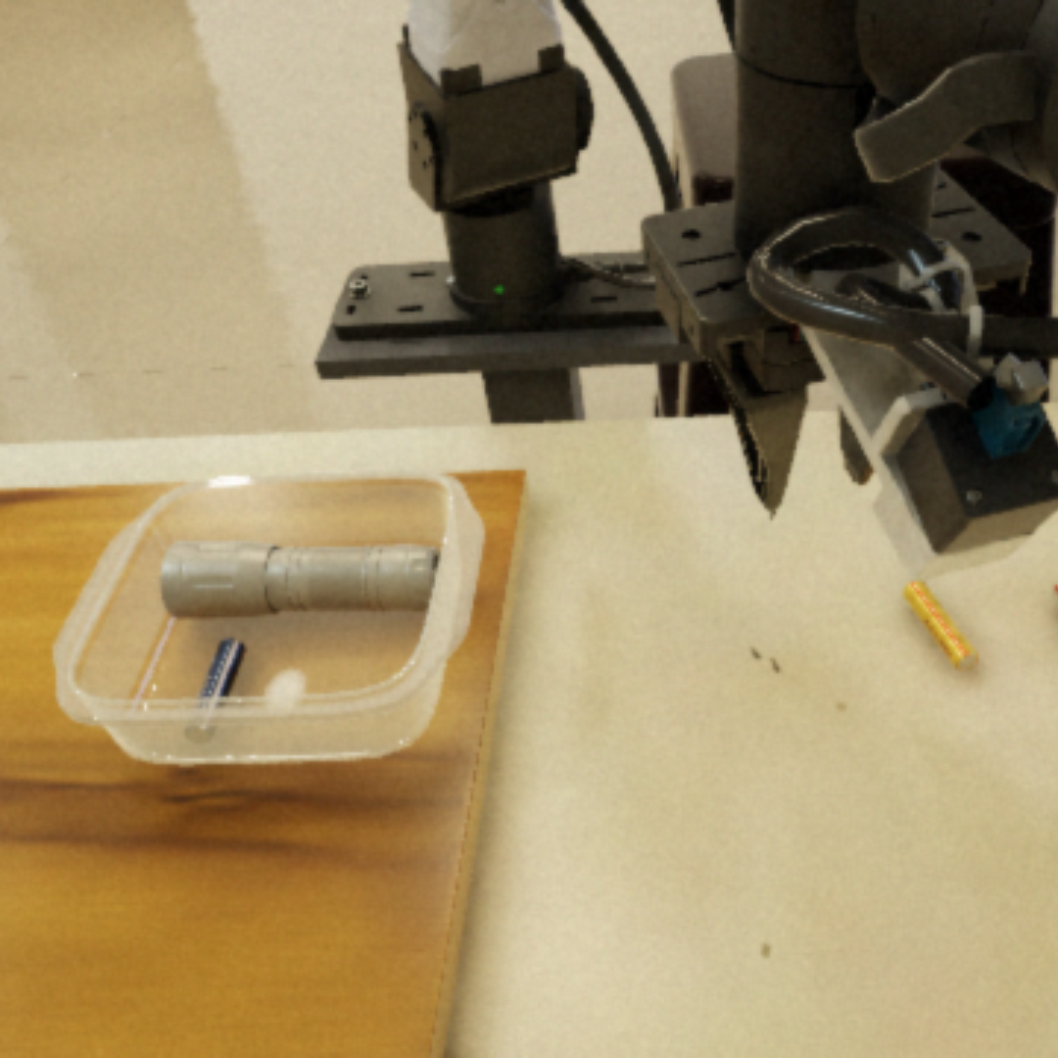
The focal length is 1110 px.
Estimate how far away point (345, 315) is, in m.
0.63
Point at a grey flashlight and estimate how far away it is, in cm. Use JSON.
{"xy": [380, 583], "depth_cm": 43.7}
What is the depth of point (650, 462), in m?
0.55
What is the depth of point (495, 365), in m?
0.62
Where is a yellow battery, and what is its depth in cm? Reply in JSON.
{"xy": [962, 653], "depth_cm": 43.0}
